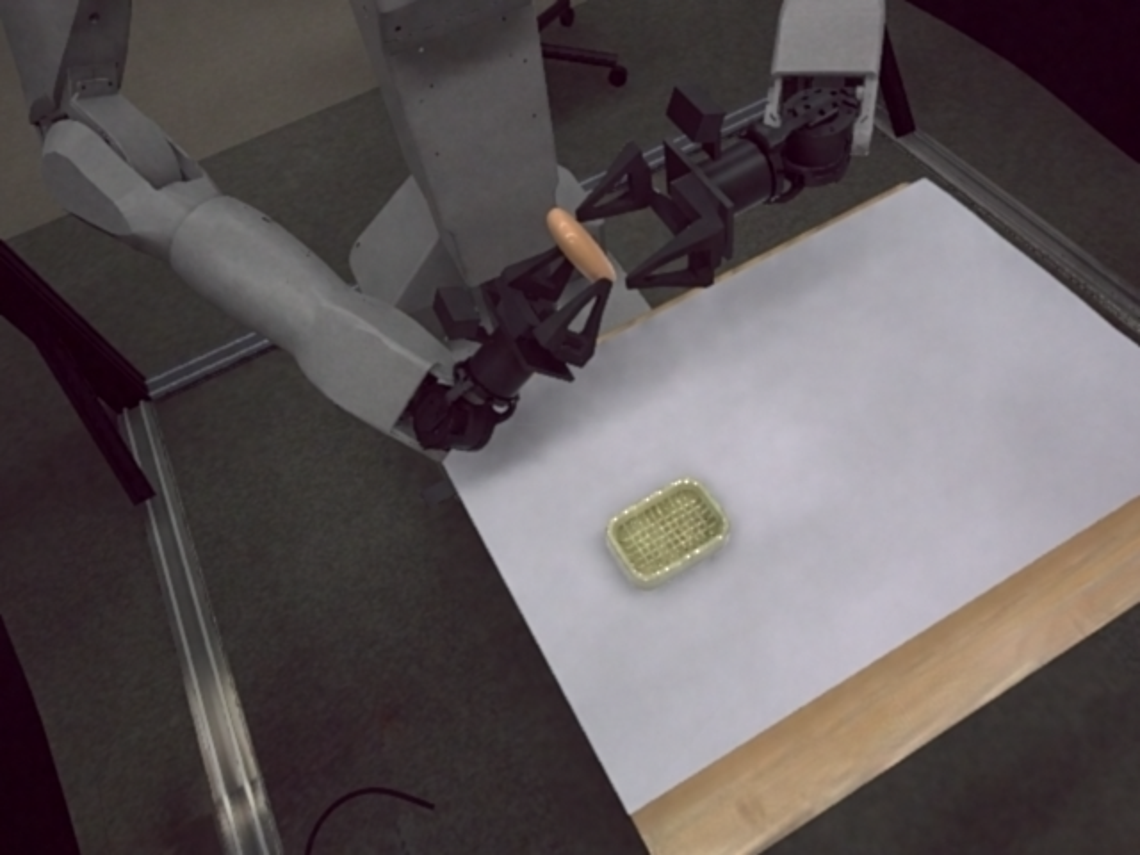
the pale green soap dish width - 127 millimetres
